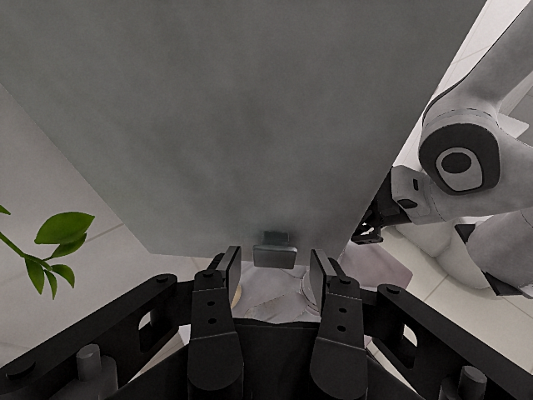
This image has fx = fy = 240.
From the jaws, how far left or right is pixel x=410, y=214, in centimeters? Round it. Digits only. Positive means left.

-24

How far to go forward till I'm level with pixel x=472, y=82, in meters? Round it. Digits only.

0.26

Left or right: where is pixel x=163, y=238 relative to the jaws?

left

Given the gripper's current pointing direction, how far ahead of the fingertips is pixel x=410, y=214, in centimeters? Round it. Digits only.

28

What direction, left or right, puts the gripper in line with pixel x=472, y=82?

right

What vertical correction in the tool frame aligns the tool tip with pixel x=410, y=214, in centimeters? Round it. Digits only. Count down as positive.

3

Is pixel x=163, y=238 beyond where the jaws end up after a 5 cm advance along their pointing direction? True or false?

False.

